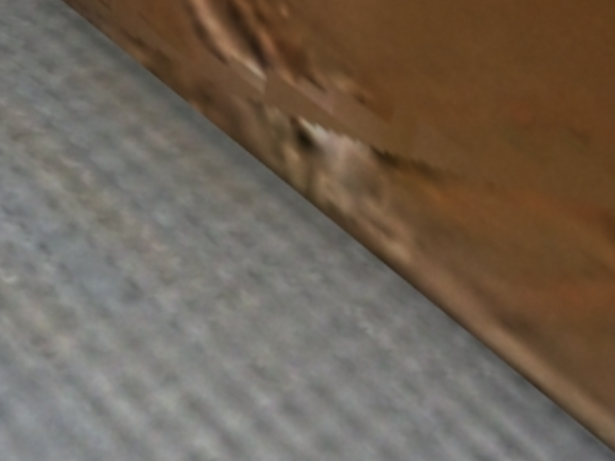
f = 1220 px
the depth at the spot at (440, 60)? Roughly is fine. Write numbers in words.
Twenty-five centimetres
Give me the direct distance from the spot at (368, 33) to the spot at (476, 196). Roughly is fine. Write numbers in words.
Four centimetres
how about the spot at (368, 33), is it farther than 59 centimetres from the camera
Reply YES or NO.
NO
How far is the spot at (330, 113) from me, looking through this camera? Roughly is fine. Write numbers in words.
Twenty-nine centimetres
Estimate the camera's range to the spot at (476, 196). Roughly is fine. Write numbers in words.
Twenty-six centimetres
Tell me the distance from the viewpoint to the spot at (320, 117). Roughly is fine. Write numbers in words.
Twenty-nine centimetres
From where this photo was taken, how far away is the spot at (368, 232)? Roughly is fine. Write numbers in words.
Twenty-nine centimetres
